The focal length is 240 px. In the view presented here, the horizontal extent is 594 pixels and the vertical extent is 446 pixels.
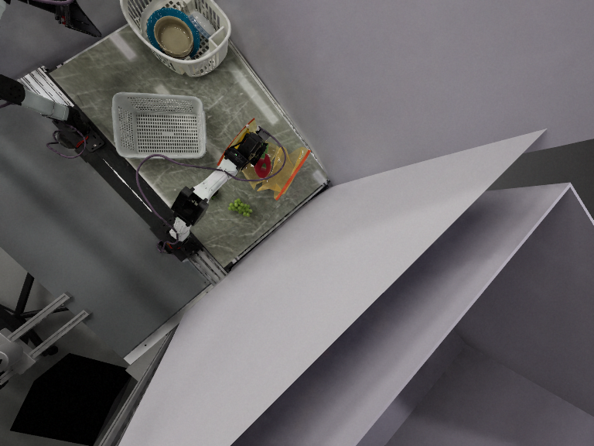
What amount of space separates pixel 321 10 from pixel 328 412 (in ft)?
3.042

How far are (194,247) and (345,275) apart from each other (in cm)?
90.6

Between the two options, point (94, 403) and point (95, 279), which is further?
point (94, 403)

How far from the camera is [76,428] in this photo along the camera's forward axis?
4.843 feet

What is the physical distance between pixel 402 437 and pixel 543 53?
6.148 feet

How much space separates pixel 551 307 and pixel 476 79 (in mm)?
727

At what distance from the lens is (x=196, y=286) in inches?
46.05

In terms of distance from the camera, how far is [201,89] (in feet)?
3.799

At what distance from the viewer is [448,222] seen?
0.381m

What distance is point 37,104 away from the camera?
789 mm

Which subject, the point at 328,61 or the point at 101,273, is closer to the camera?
the point at 328,61

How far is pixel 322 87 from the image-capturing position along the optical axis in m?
0.856

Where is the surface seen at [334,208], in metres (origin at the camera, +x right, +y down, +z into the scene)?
(0.135, -0.052, 0.871)

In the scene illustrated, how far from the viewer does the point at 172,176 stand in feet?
3.737

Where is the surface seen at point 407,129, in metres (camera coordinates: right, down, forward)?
(0.302, -0.255, 0.662)

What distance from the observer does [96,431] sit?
150.1 centimetres
